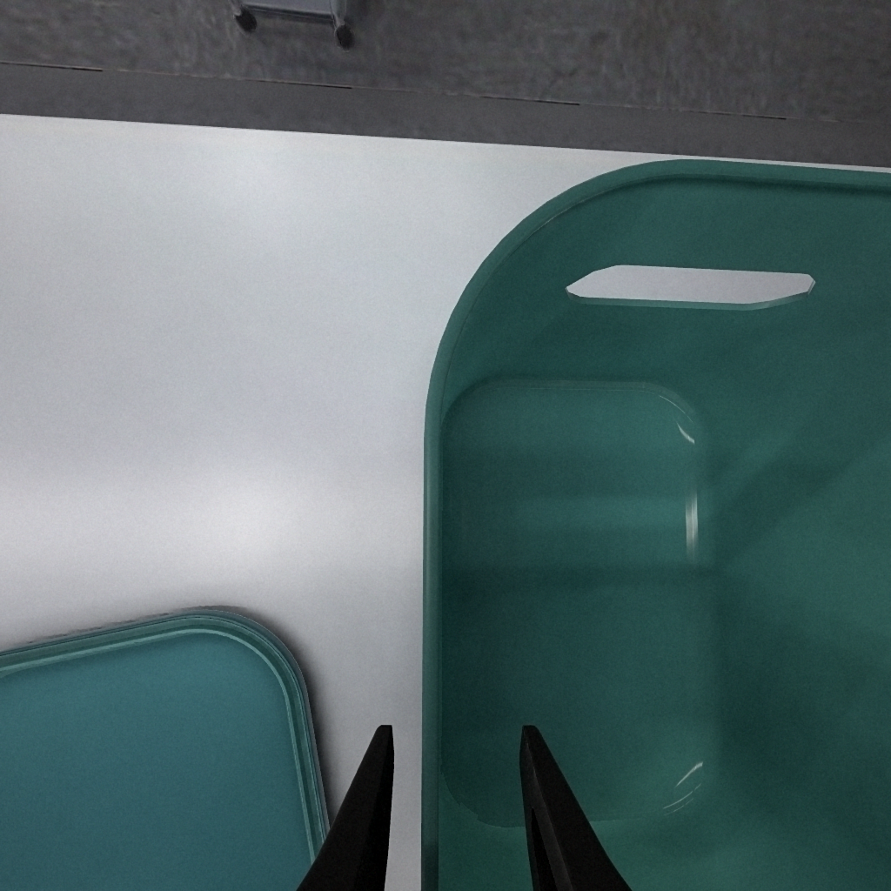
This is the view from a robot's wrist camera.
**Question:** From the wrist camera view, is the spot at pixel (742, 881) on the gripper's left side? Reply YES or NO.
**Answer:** NO.

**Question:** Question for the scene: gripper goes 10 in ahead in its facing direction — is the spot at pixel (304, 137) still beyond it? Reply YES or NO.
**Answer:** NO.

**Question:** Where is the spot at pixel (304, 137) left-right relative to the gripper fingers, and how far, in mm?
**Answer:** Left by 78 mm.

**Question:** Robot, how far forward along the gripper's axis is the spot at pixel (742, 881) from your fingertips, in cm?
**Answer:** 2.5 cm.

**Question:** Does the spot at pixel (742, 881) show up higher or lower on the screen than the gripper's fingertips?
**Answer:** Lower.

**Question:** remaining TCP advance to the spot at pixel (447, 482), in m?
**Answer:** 0.127 m.

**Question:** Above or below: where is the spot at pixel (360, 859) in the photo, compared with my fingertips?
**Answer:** Below.

